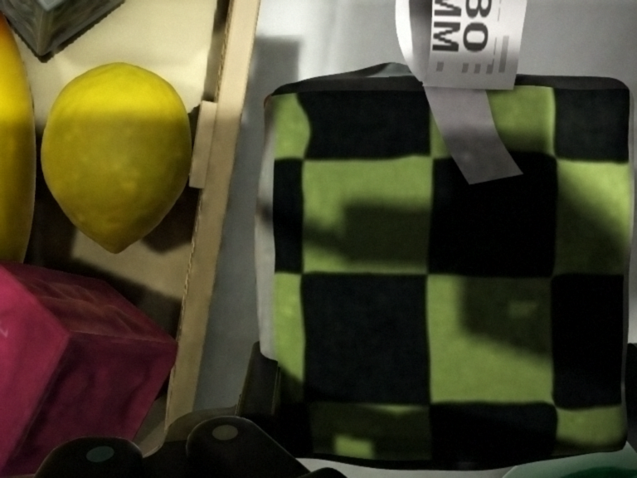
### For this image, determine the depth of the yellow lemon at column 130, row 150.
a: 34.3 centimetres
b: 23.4 centimetres
b: 23.4 centimetres

### am i right that the surface at column 221, row 251 is further from camera than the surface at column 498, row 269
a: No
b: Yes
b: Yes

### Work out how far the surface at column 287, row 73 is from the camera's viewpoint.
a: 29.6 centimetres
b: 53.0 centimetres
a: 29.6 centimetres

